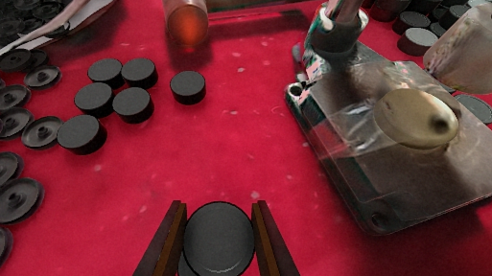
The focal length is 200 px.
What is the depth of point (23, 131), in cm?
17.3
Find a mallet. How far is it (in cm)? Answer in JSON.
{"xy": [189, 6], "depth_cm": 19.7}
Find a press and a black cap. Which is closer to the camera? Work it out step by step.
Press: at (365, 142), depth ≈ 13.8 cm
Black cap: at (206, 254), depth ≈ 8.7 cm
Comparison: 8.7 < 13.8
Closer to the camera: black cap
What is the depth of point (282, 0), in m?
0.24
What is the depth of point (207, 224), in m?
0.09
